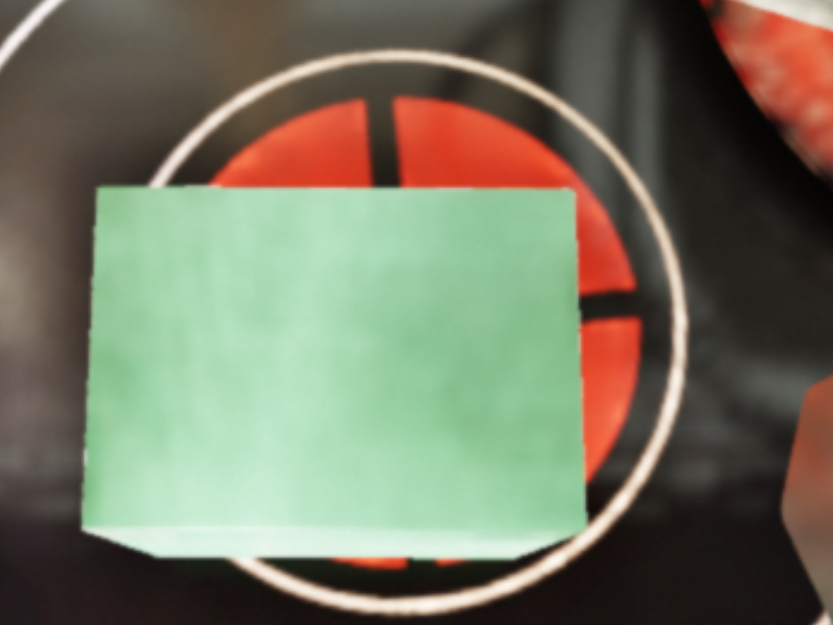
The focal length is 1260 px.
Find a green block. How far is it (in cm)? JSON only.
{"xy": [289, 376], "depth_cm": 9.4}
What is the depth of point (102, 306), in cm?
9.5
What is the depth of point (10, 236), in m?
0.136
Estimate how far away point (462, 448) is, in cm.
9.3
